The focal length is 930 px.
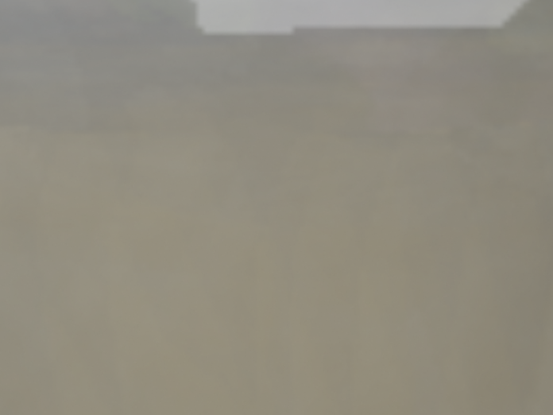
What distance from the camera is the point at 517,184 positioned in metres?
0.03

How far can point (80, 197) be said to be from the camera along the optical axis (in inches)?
1.27

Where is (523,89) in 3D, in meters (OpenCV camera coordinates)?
(0.008, -0.004, 0.030)

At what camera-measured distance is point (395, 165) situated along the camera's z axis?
1.21 inches

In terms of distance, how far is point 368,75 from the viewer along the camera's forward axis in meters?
0.03

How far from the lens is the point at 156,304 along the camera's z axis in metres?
0.03

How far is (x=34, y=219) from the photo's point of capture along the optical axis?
0.03 meters

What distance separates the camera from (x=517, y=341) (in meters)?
0.04

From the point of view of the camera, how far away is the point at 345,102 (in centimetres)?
3.0

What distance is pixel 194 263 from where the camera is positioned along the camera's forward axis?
3.3 centimetres

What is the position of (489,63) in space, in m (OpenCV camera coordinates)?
(0.007, -0.005, 0.030)

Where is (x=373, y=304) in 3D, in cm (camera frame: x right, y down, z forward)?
(0.3, 0.3, 3.4)
